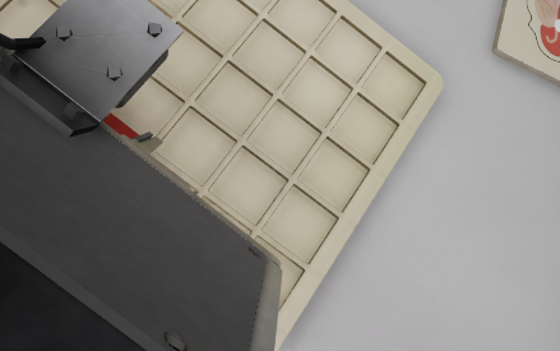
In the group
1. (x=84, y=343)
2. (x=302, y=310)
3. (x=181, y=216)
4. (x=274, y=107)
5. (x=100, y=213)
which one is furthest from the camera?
(x=274, y=107)

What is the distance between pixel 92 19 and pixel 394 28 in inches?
7.99

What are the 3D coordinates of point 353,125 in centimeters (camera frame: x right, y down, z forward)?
(3.7, -2.5, 30.4)

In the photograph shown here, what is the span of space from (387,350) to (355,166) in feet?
0.285

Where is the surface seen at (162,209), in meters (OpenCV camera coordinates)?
(-0.027, 0.008, 0.145)

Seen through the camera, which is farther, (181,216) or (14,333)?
(181,216)

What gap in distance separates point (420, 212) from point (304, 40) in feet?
0.340

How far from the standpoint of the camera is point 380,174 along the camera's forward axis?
0.977 feet

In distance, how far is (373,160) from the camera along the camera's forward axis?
0.991ft

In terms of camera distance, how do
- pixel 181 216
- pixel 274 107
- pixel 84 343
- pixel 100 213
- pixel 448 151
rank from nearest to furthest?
pixel 84 343
pixel 100 213
pixel 181 216
pixel 274 107
pixel 448 151

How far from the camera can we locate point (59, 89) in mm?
158

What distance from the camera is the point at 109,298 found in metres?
0.096

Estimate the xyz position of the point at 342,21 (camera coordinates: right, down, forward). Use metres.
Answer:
(0.032, -0.079, 0.317)

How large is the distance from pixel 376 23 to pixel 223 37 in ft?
0.280

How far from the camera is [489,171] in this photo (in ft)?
1.060

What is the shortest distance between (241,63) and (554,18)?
0.624ft

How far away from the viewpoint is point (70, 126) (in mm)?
143

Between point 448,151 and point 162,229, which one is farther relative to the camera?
point 448,151

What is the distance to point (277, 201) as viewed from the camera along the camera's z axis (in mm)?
281

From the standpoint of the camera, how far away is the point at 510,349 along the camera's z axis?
0.302m

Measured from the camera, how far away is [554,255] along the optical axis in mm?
321

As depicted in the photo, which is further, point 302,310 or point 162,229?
point 302,310

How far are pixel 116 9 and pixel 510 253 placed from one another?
0.774 feet
